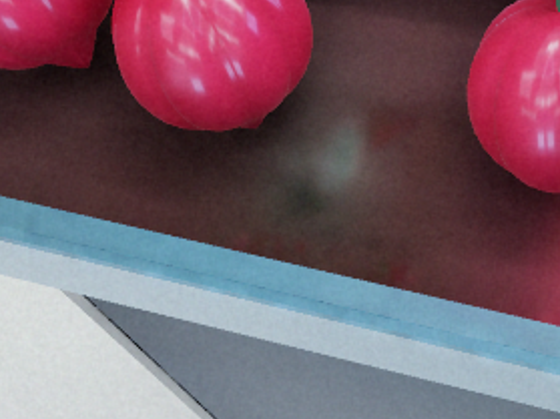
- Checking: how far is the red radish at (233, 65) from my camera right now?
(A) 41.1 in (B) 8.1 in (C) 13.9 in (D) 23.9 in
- C
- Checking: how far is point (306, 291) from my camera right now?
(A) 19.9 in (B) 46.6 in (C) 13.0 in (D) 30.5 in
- C
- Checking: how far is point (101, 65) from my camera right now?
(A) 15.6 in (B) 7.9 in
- A
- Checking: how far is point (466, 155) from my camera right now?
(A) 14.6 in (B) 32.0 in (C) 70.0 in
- A
